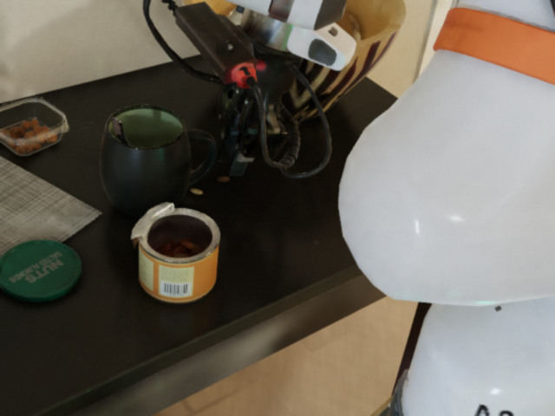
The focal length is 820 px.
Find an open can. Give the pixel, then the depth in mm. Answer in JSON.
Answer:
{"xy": [163, 218], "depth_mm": 887}

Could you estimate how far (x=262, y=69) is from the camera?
0.903 m

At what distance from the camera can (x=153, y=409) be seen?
883 mm

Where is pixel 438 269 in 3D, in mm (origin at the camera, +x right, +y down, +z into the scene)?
(75, 28, 382)

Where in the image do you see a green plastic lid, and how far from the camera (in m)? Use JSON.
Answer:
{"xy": [21, 278], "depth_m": 0.856}

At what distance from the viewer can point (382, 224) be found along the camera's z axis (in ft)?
1.263

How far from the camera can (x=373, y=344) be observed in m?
1.842

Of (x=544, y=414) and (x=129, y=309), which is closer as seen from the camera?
(x=544, y=414)

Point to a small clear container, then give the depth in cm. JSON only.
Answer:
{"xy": [17, 111], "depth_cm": 107.0}

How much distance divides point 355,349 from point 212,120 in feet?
2.809

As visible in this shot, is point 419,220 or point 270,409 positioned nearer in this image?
point 419,220

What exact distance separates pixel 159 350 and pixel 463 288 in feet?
1.564

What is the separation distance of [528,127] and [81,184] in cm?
72.2

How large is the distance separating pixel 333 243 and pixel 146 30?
1.502 feet

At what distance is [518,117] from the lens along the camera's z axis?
371 millimetres

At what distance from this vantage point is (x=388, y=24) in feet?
3.676

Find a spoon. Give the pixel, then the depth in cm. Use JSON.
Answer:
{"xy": [117, 130], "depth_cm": 85.7}

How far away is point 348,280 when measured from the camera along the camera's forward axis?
944 millimetres

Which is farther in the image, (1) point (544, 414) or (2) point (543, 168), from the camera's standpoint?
(1) point (544, 414)

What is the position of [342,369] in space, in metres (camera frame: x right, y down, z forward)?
(0.140, 0.351, 1.777)

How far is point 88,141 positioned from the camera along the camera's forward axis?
1070 mm

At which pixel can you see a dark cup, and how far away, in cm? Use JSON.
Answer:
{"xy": [150, 136], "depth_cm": 98.3}
